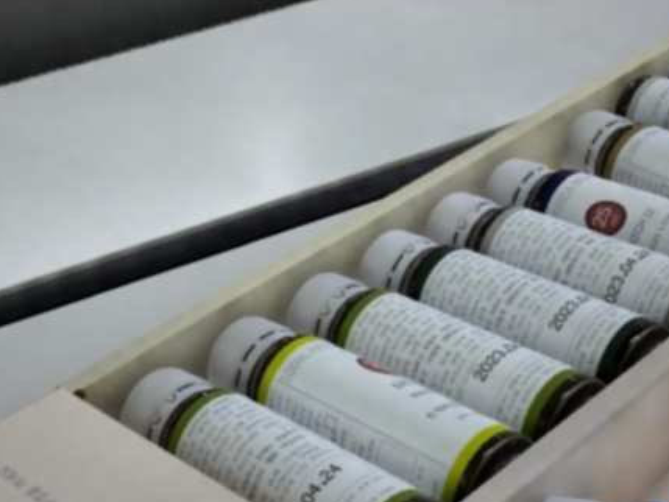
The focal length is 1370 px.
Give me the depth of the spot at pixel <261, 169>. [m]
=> 0.434 metres
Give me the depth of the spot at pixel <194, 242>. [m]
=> 0.407 metres
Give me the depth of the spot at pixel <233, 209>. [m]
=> 0.412 metres
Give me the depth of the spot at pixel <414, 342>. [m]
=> 0.296 metres
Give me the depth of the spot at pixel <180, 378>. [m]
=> 0.293 metres
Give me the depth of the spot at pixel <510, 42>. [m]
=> 0.504 metres
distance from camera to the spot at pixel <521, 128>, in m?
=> 0.375 metres
